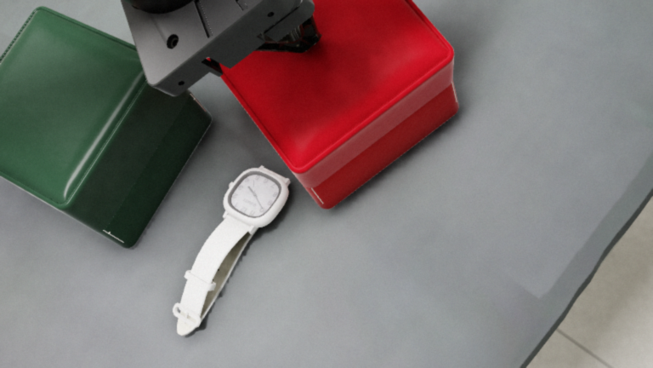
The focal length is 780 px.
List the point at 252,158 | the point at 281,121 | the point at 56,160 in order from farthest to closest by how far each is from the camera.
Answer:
the point at 252,158, the point at 56,160, the point at 281,121

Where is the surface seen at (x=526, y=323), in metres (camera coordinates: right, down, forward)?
(0.103, 0.071, 0.400)

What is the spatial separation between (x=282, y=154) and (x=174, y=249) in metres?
0.12

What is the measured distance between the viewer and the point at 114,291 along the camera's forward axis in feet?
1.54

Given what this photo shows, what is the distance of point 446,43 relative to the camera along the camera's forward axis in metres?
0.39

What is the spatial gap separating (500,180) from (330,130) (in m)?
0.11

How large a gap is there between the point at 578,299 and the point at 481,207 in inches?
29.70

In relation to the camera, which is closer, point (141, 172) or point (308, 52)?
point (308, 52)

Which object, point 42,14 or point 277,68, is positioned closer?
point 277,68

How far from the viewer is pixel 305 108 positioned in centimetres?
38.3

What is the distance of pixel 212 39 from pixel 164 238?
0.710 ft

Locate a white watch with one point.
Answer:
(206, 278)

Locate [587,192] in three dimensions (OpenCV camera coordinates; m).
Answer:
(0.139, 0.004, 0.416)

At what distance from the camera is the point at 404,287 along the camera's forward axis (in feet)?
1.39

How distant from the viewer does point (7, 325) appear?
47.9 cm

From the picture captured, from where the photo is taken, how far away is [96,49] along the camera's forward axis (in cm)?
43.9

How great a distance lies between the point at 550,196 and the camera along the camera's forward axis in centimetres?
42.1

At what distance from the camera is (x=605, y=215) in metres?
0.41
